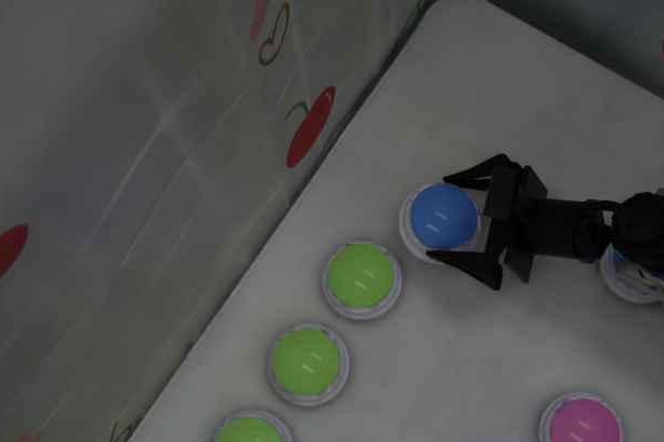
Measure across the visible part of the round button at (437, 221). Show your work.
Physical span ≈ 8.4 cm
Edges: (402, 238), (475, 204)
Span in pixels = √((475 − 402)² + (238 − 204)²) = 81 px
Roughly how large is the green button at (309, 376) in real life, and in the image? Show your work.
Physical span ≈ 8.6 cm
Edges: (309, 324), (309, 406)
Span in pixels = 406 − 324 = 82 px
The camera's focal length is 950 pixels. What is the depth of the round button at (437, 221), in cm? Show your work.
Depth = focal length × physical span ÷ span in pixels = 950 × 8.4 ÷ 81 = 98.5 cm
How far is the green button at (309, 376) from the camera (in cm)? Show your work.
Depth = focal length × physical span ÷ span in pixels = 950 × 8.6 ÷ 82 = 99.6 cm
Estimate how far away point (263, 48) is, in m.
0.745
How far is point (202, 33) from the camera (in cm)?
63.8
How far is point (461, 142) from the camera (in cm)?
109.2
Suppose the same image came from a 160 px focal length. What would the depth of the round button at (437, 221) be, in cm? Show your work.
Depth = focal length × physical span ÷ span in pixels = 160 × 8.4 ÷ 81 = 16.6 cm
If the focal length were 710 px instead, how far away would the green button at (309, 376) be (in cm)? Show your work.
Depth = focal length × physical span ÷ span in pixels = 710 × 8.6 ÷ 82 = 74.5 cm
